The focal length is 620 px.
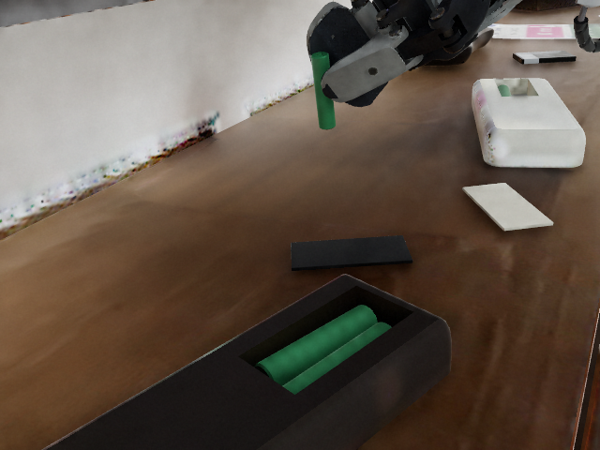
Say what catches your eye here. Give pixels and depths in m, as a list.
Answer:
- black remote battery cover (398, 255): 0.260 m
- flat printed rectangle (543, 31): 0.736 m
- white air conditioner remote (521, 116): 0.365 m

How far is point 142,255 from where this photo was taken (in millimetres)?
279

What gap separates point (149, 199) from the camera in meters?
0.339

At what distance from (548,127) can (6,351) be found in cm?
29.2

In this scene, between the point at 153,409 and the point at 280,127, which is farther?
the point at 280,127

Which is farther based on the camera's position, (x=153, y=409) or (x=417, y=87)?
(x=417, y=87)

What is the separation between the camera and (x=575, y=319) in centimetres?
21.6

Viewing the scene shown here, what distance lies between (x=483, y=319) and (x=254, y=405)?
0.323ft

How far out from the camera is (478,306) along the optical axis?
22.6cm

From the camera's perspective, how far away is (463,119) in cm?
43.9

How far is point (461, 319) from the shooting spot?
0.720 ft

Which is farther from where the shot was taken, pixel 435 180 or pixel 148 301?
pixel 435 180

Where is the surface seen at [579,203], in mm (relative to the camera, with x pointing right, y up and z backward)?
(137, 10, -301)

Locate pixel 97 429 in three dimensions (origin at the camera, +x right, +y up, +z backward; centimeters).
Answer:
(-5.1, -5.1, -15.4)

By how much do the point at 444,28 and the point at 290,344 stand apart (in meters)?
0.194

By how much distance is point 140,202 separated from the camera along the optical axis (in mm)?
336

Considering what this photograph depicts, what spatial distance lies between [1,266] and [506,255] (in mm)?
222

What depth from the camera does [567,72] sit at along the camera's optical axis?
1.803 feet
